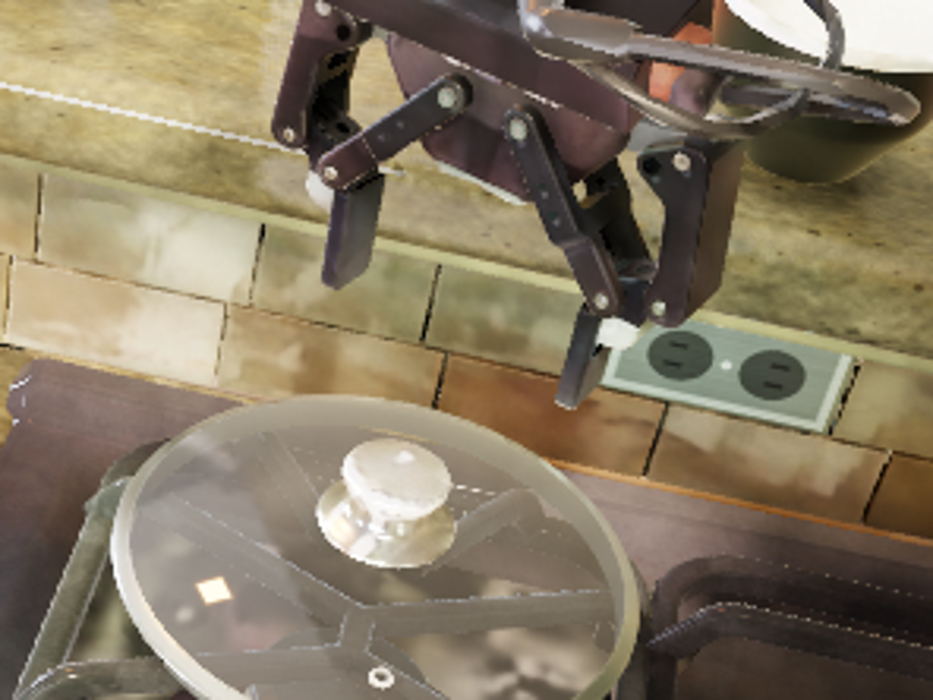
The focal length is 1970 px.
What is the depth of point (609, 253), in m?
0.61
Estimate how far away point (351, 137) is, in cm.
63.6
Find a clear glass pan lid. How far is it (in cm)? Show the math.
Position in the image: (323, 528)
Opposite edges: (113, 517), (633, 647)
Size in the image = sqrt((633 - 113)^2 + (647 - 517)^2) = 536 px
Actual size: about 19.2 cm
Depth = focal length * actual size / size in the image = 1970 * 19.2 / 536 = 70.6 cm
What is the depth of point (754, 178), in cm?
78.9
